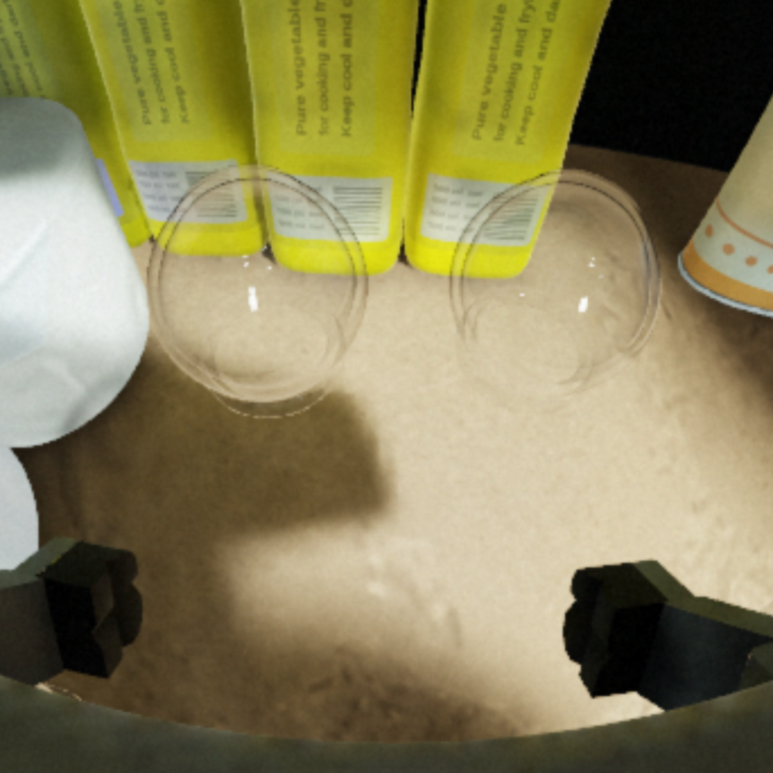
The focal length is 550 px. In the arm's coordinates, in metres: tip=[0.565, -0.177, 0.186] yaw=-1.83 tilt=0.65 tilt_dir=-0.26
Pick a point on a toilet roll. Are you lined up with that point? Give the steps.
Toilet roll: pixel (32, 355)
Spot straight below the gripper: (354, 626)
Offset right in the image ≈ -0.108 m
Offset up in the image ≈ 0.067 m
Image right, in the arm's axes = (cos(yaw), sin(yaw)) = (cos(-1.83), sin(-1.83)) = (-0.256, -0.967)
Image up, in the arm's axes = (-sin(yaw), cos(yaw)) = (0.967, -0.256)
Move = offset right × image right + offset up × image up = -0.108 × (-0.256, -0.967) + 0.067 × (0.967, -0.256) = (0.092, 0.087) m
Target = tip + move = (0.565, -0.177) + (0.092, 0.087) = (0.657, -0.090) m
Distance to move = √(0.092² + 0.087²) = 0.127 m
Lined up (within 0.02 m)? 0.127 ≥ 0.02, so no
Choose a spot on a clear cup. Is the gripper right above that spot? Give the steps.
Clear cup: pixel (593, 283)
Spot straight below the gripper: (354, 626)
Offset right in the image ≈ 0.065 m
Offset up in the image ≈ 0.084 m
Image right, in the arm's axes = (cos(yaw), sin(yaw)) = (cos(-1.83), sin(-1.83)) = (-0.256, -0.967)
Image up, in the arm's axes = (-sin(yaw), cos(yaw)) = (0.967, -0.256)
Move = offset right × image right + offset up × image up = 0.065 × (-0.256, -0.967) + 0.084 × (0.967, -0.256) = (0.065, -0.084) m
Target = tip + move = (0.565, -0.177) + (0.065, -0.084) = (0.630, -0.261) m
Distance to move = √(0.065² + (-0.084)²) = 0.106 m
Lined up (within 0.02 m)? 0.106 ≥ 0.02, so no
